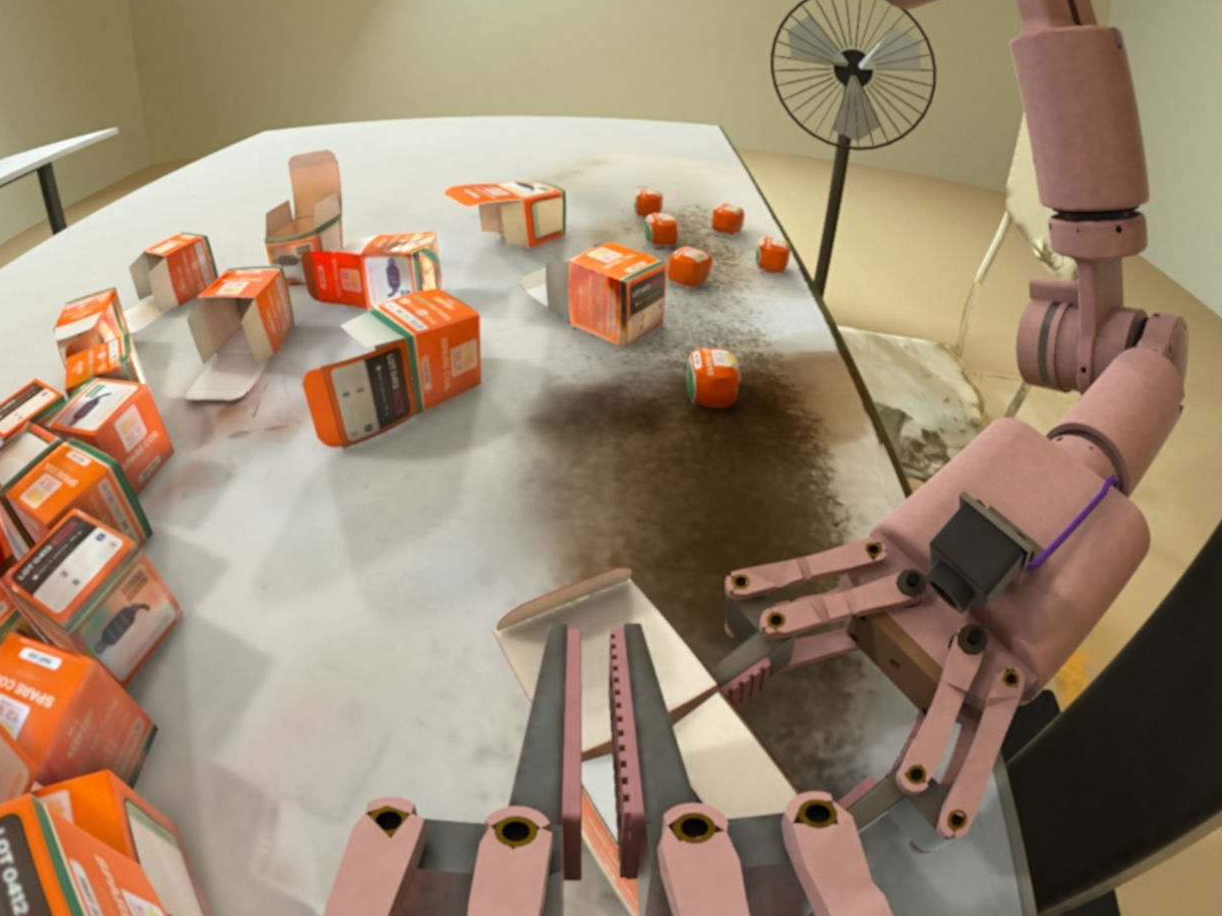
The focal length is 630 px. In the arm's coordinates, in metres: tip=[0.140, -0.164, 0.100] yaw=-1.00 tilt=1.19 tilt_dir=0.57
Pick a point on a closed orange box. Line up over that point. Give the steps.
Closed orange box: pixel (67, 595)
Where the gripper would land: (591, 723)
Gap right in the picture ≈ -0.193 m
Gap up in the picture ≈ 0.023 m
Picture right, in the arm's axes = (cos(yaw), sin(yaw)) = (cos(-1.00), sin(-1.00)) = (0.540, -0.841)
Picture up, in the arm's axes = (-sin(yaw), cos(yaw)) = (0.841, 0.540)
Move = gap right · picture right + gap up · picture up = -0.193 · (0.540, -0.841) + 0.023 · (0.841, 0.540) = (-0.085, 0.175) m
New position = tip + move = (0.140, -0.164) + (-0.085, 0.175) = (0.055, 0.011) m
Distance to move = √((-0.085)² + 0.175²) = 0.195 m
Lined up before moving (within 0.02 m)? 0.195 ≥ 0.02, so no
